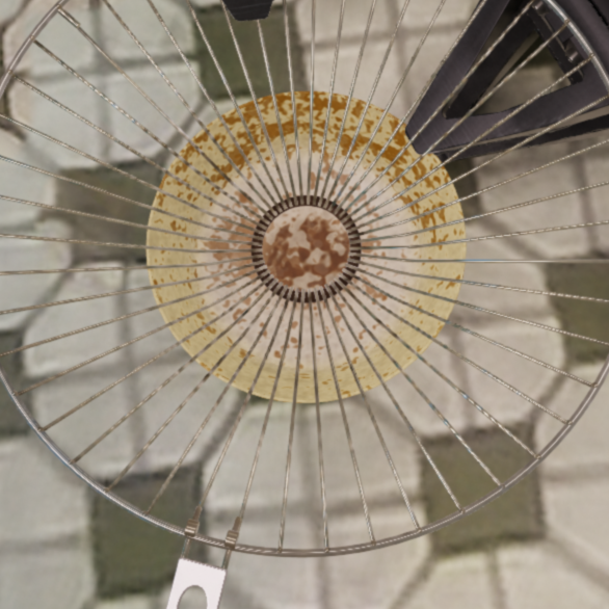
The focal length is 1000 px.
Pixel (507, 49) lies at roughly 37.9cm from the camera.
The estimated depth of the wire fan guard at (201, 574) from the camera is 28.8cm.
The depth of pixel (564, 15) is 31.2cm.
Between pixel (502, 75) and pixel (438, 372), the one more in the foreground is pixel (438, 372).
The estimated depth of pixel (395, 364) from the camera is 33.7cm.
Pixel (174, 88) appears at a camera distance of 34.6cm.
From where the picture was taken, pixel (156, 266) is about 34.7cm away.
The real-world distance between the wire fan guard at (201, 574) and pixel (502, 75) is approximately 22.2cm.
